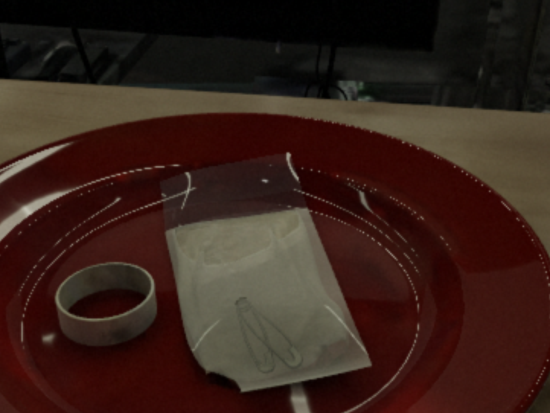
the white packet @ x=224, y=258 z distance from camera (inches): 12.6
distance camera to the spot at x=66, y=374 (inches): 10.9
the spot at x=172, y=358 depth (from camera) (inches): 11.1
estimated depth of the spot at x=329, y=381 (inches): 10.7
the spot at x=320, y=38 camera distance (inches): 39.6
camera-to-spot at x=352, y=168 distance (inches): 14.8
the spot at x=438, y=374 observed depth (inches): 10.1
